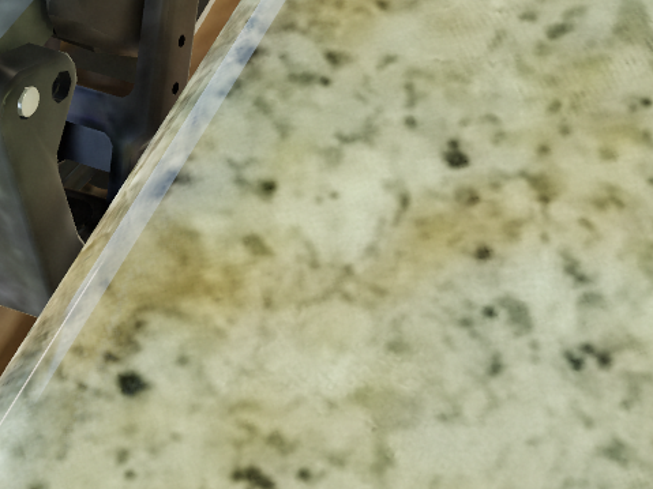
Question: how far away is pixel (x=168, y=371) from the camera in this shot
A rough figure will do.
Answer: 32 cm

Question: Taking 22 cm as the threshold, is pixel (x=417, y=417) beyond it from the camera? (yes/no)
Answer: Yes

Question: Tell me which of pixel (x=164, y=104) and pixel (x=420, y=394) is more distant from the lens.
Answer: Pixel (x=164, y=104)

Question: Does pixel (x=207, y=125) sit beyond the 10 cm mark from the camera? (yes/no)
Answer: Yes

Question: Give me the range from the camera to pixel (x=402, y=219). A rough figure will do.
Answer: 33 cm

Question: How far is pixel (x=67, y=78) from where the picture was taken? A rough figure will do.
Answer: 36 cm

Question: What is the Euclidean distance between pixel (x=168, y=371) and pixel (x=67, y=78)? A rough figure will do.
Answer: 7 cm

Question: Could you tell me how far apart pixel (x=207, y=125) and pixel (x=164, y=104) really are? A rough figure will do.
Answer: 4 cm

